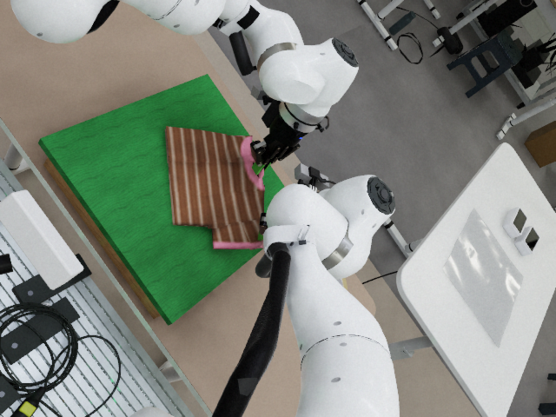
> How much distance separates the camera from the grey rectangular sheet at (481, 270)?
Around 195.9 cm.
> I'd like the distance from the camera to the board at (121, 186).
Around 102.8 cm.
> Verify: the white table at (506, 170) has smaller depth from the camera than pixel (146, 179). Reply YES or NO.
NO.
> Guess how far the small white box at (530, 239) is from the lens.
Around 220.7 cm.
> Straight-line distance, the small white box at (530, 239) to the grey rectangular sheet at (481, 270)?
Around 41.4 cm.
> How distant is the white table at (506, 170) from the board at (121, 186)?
Around 198.9 cm.
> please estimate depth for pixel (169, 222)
Around 106.4 cm.
